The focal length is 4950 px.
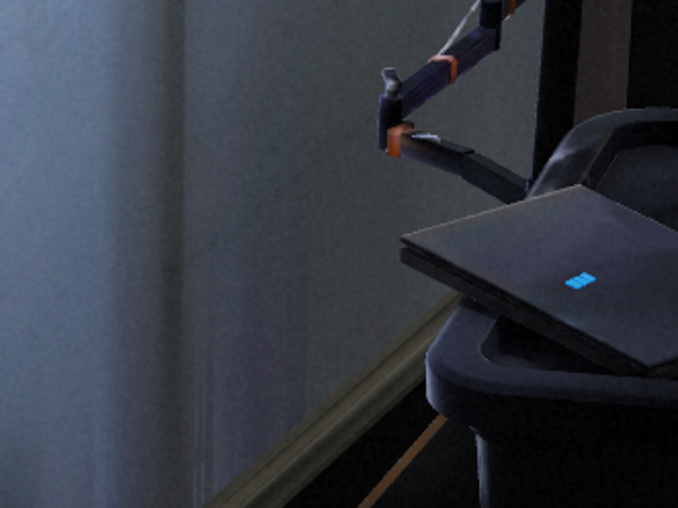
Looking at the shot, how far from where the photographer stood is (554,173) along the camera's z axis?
171.94 inches

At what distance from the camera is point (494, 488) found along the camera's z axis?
13.182ft

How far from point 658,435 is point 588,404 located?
0.06 meters

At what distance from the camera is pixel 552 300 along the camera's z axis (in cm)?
404.9

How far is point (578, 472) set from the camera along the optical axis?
398.0 cm

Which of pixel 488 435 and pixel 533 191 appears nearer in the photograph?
pixel 488 435

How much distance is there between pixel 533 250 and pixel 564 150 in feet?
0.97

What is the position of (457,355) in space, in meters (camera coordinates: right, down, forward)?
(0.096, 0.082, 3.996)

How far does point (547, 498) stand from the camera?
399.9 centimetres

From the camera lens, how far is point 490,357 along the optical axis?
403.4cm

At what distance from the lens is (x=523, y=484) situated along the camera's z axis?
399.9 centimetres

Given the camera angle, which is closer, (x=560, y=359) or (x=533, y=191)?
(x=560, y=359)

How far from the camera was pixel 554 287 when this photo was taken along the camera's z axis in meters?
4.07

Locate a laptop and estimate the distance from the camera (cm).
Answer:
(560, 255), 413.5 cm

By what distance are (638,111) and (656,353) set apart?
580mm

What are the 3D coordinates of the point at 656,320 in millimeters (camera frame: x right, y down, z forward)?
(258, 54, 4023)

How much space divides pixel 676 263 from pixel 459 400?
278 mm
